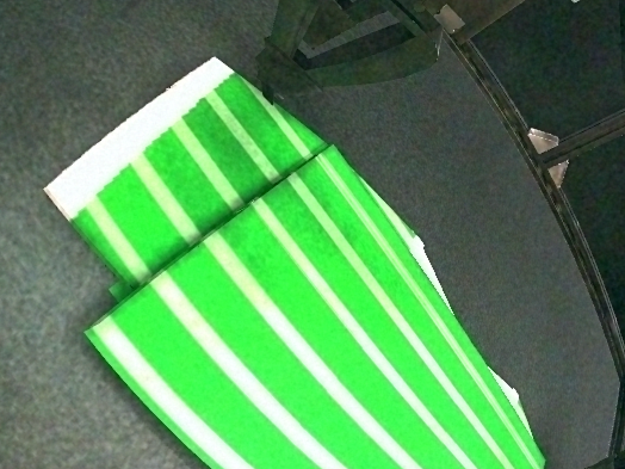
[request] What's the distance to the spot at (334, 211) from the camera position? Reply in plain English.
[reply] The spot at (334, 211) lies at roughly 7.3 in from the camera.
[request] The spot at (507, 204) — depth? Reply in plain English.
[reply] Seen from the camera, the spot at (507, 204) lies at a depth of 13.0 in.
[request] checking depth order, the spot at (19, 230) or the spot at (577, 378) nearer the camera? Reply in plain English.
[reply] Of the spot at (19, 230) and the spot at (577, 378), nearest the camera position is the spot at (19, 230).
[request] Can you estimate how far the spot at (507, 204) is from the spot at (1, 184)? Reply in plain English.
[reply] The distance separating the spot at (1, 184) and the spot at (507, 204) is roughly 14.6 in.
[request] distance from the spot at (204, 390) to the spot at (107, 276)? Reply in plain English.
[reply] As the crow flies, the spot at (204, 390) to the spot at (107, 276) is 2.2 in.
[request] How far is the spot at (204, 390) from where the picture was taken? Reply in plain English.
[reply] Judging by eye, the spot at (204, 390) is 4.9 in from the camera.
